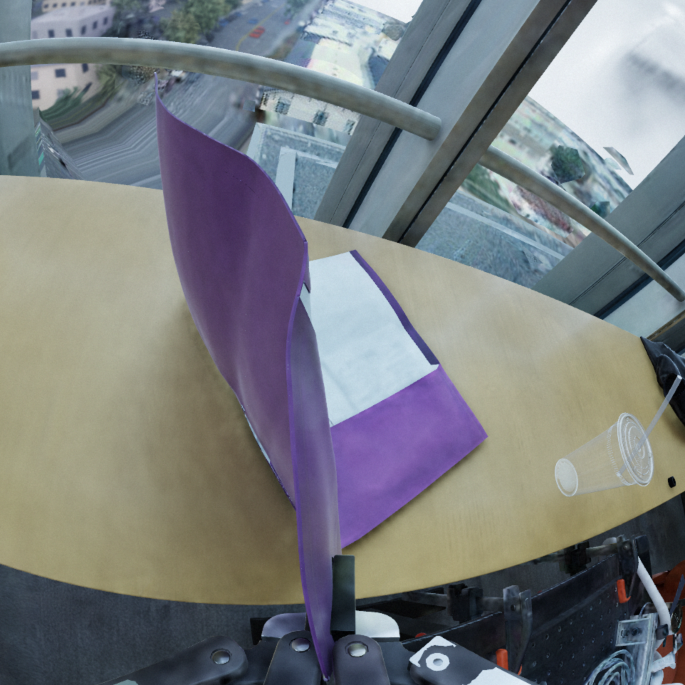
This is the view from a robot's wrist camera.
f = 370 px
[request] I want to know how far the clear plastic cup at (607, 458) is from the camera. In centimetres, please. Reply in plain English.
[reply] The distance between the lens and the clear plastic cup at (607, 458) is 34 centimetres.
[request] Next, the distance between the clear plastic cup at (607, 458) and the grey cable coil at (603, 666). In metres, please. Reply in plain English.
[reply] From the clear plastic cup at (607, 458) to the grey cable coil at (603, 666) it is 0.30 metres.
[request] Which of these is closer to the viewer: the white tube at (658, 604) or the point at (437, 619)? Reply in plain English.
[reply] Of the white tube at (658, 604) and the point at (437, 619), the shallower in depth is the white tube at (658, 604).
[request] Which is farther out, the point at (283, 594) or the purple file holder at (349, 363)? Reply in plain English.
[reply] Between the point at (283, 594) and the purple file holder at (349, 363), the one lying at greater depth is the purple file holder at (349, 363).
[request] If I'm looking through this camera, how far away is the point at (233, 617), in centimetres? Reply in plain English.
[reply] The point at (233, 617) has a depth from the camera of 74 centimetres.
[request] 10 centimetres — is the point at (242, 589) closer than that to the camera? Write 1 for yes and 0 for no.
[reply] 0
